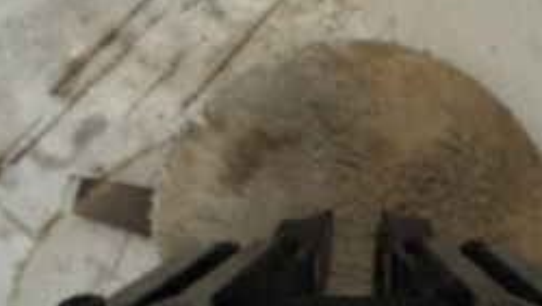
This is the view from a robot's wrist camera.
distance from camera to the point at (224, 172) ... 20.4 cm
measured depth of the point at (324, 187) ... 20.1 cm
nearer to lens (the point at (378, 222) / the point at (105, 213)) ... The point at (378, 222)
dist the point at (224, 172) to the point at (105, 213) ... 6.9 cm
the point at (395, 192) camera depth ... 20.2 cm
